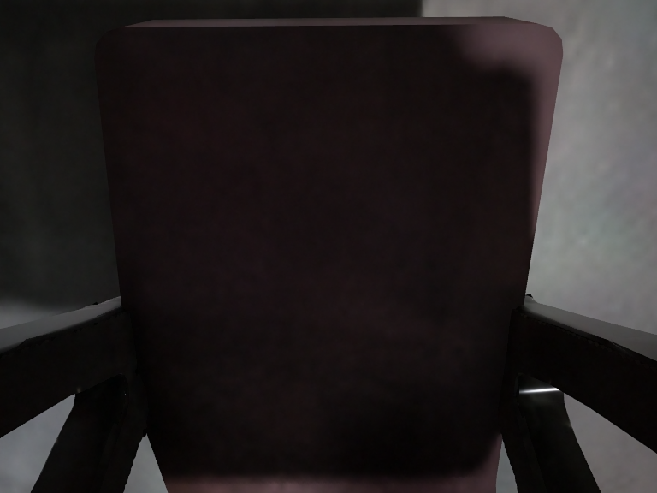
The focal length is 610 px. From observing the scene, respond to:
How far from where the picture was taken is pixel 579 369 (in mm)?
66

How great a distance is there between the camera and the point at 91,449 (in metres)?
0.08

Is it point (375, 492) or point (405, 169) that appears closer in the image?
point (405, 169)

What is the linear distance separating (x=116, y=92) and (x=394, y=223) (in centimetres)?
3.9

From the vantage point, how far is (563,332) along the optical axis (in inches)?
2.74

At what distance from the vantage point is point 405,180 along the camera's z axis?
79 millimetres

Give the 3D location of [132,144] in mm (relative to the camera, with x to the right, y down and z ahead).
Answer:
(-25, -13, 77)

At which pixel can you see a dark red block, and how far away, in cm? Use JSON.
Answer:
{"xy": [328, 353], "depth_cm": 8.9}

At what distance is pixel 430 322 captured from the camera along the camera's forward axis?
87mm

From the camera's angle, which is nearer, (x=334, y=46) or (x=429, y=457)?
(x=334, y=46)

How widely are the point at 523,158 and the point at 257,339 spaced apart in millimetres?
44

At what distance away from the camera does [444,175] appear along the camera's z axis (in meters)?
0.08

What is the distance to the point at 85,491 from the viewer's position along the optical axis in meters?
0.08

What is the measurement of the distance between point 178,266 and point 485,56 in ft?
0.16

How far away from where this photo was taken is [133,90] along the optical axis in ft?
0.24

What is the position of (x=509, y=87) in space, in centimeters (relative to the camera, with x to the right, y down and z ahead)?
(2.2, -1.9, 7.4)
